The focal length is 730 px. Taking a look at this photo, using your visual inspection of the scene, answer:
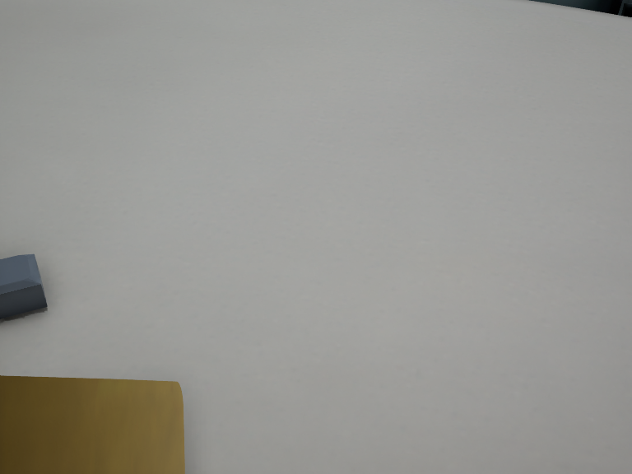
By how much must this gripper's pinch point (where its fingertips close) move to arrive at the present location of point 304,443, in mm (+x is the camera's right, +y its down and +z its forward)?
(-14, 9, 26)

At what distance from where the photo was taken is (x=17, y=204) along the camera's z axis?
0.507 feet

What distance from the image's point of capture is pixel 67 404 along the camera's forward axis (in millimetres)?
49

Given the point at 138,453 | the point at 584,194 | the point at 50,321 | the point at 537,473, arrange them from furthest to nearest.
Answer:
1. the point at 584,194
2. the point at 50,321
3. the point at 537,473
4. the point at 138,453

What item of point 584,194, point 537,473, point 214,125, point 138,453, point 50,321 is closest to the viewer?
point 138,453

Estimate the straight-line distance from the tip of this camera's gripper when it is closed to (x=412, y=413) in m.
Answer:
0.032

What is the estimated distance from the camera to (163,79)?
0.201 meters

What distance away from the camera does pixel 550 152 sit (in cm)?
17.5

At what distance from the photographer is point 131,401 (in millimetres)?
63

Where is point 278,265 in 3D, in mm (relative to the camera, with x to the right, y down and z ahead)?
(-7, 5, 141)

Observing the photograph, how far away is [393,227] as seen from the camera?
0.151m

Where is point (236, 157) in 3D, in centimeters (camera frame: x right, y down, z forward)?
(-1.9, -1.9, 17.1)

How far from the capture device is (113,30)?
0.744 ft

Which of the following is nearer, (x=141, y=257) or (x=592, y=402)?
(x=592, y=402)

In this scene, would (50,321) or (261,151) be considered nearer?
(50,321)

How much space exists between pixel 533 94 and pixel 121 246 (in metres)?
0.119

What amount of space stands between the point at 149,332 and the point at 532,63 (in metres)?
0.144

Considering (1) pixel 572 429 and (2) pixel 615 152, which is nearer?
(1) pixel 572 429

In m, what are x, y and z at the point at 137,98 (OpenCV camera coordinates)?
(-0.047, -0.037, 0.192)

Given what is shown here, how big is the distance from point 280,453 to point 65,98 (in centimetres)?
12.4

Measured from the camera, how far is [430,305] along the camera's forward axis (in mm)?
133

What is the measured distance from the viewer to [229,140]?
17.7cm

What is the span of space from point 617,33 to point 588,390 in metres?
0.155

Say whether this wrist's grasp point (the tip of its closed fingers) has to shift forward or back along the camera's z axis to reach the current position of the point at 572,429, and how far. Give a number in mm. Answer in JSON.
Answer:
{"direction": "forward", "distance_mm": 29}

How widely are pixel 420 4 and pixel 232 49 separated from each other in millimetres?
72

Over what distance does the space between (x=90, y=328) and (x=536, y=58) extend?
6.08 inches

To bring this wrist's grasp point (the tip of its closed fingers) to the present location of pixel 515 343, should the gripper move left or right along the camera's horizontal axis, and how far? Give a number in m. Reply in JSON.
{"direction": "right", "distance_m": 0.022}
